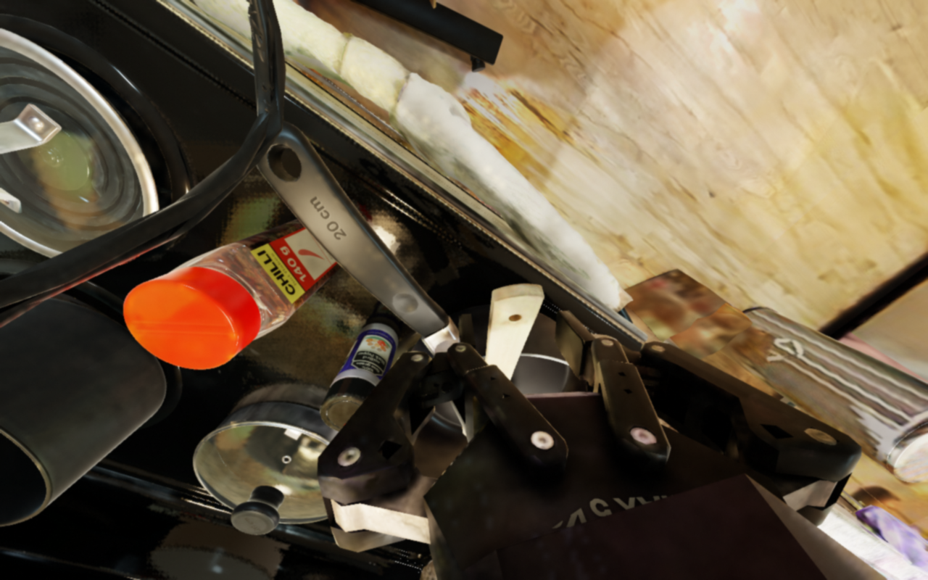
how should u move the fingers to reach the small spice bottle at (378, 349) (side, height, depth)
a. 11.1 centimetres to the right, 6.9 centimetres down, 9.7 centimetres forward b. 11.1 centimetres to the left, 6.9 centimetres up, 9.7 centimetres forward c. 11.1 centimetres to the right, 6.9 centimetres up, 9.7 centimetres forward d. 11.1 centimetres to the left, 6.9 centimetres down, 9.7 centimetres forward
d
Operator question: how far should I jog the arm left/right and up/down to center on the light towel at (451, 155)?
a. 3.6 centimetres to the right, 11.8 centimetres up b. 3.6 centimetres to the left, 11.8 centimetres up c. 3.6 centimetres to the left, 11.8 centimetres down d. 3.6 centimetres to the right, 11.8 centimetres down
b
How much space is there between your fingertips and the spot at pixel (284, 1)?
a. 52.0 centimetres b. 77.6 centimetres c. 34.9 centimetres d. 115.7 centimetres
c
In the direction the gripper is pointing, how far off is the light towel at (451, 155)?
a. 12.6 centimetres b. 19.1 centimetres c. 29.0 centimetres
b
